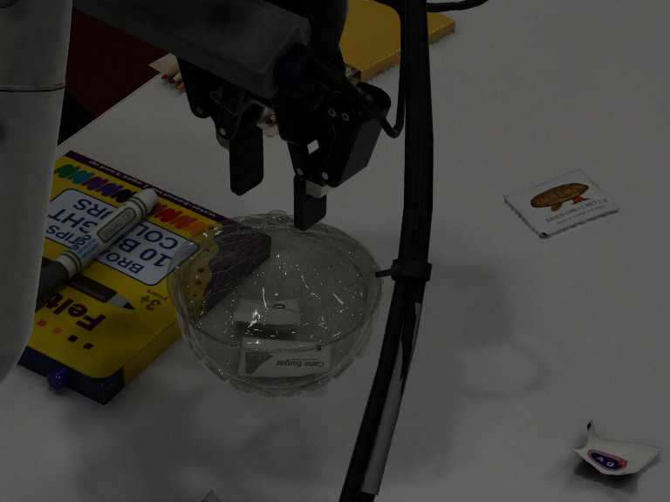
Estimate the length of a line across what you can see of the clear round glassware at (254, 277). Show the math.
Actual size ≈ 12.4 cm
Opposite edges: (174, 254), (373, 312)
Apparent size = √((373 − 174)² + (312 − 254)²) = 207 px
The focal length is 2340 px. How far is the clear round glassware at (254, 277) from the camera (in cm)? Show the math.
Depth = focal length × actual size ÷ apparent size = 2340 × 12.4 ÷ 207 = 140.2 cm
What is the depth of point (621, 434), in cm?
134.4
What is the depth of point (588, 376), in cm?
138.2
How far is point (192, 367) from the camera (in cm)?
138.5
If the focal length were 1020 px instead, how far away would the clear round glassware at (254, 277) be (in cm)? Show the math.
Depth = focal length × actual size ÷ apparent size = 1020 × 12.4 ÷ 207 = 61.1 cm
